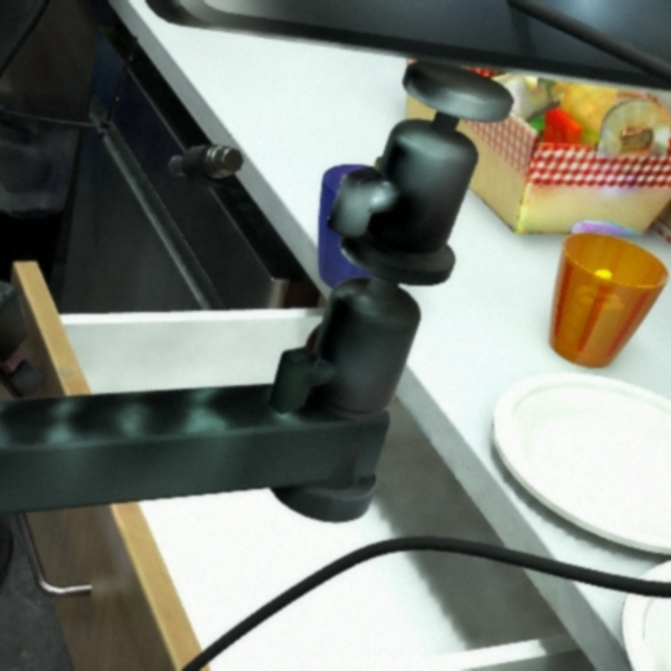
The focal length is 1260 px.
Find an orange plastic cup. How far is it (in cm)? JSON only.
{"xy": [614, 305], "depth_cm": 88.9}
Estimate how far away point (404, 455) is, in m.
1.068
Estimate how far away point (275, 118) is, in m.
1.220
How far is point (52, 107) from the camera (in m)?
2.274
